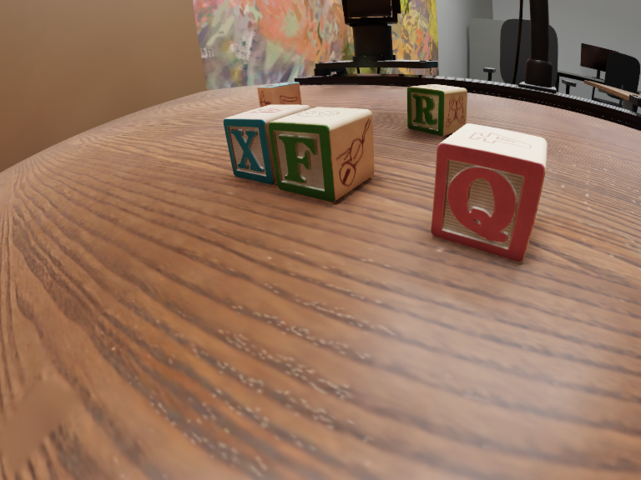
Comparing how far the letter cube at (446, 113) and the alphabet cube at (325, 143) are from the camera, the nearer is the alphabet cube.
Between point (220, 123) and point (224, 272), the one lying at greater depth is point (220, 123).
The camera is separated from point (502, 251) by 3.2 inches.
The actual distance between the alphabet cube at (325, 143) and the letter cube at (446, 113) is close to 4.5 inches.
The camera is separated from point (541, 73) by 12.6 inches.
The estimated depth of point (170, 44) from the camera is 26.9 inches.
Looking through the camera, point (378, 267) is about 3.4 inches away.
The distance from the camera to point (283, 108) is 5.5 inches.
